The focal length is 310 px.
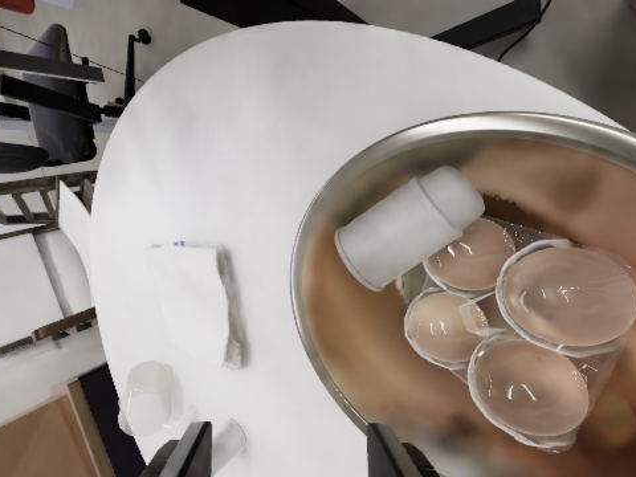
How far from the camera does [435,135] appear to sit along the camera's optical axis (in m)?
0.142

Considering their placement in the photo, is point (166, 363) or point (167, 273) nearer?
point (167, 273)

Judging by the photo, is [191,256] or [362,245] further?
[191,256]

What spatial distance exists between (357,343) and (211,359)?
0.196m

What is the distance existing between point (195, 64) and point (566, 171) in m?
0.320

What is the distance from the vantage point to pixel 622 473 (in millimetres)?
147

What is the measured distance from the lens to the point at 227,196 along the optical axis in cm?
32.5

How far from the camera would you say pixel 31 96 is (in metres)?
0.897

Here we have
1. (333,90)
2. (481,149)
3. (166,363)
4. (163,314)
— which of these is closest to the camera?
(481,149)

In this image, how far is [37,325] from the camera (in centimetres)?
111.1

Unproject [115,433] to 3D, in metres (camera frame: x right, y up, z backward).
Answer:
(-0.658, -0.632, -0.931)

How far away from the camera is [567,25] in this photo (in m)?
0.730

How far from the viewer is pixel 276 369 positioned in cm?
34.2

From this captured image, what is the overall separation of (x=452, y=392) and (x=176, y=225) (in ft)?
1.125

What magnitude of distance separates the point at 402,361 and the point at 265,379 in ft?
0.629

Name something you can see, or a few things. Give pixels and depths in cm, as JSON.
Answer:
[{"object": "white folded towel", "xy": [199, 278], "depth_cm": 34.4}, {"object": "grey cylindrical container", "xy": [448, 199], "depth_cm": 15.3}, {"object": "office chair", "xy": [60, 138], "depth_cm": 109.6}, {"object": "clear plastic cup", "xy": [139, 410], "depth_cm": 43.5}, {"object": "clear four-lobed container", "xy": [563, 302], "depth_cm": 13.0}]

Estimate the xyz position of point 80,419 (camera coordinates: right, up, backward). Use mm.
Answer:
(-741, -561, -879)

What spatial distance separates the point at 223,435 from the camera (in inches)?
15.30
